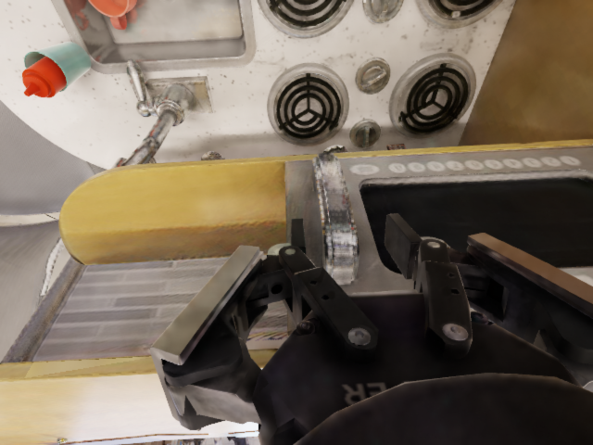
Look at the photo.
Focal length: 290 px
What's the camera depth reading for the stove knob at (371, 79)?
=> 0.431 m.
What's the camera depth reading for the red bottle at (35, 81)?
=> 0.341 m.
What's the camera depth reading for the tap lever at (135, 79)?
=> 0.400 m.
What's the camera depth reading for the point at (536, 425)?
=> 0.035 m.
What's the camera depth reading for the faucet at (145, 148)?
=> 0.329 m.
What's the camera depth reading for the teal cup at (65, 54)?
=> 0.370 m.
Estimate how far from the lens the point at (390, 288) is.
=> 0.163 m.
